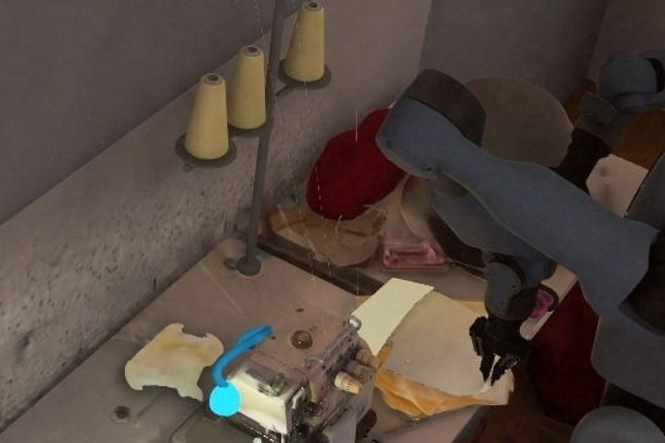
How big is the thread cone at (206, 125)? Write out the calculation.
Actual size: about 12.3 cm
Opposite edges: (206, 74), (206, 158)
Apparent size = 158 - 74 = 84 px
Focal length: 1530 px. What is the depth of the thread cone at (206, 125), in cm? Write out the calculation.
Depth = focal length * actual size / apparent size = 1530 * 12.3 / 84 = 224.0 cm
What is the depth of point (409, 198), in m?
2.699
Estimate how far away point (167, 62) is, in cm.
222.0
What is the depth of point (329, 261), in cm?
258.8
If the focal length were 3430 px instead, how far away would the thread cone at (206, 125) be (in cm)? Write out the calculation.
Depth = focal length * actual size / apparent size = 3430 * 12.3 / 84 = 502.2 cm
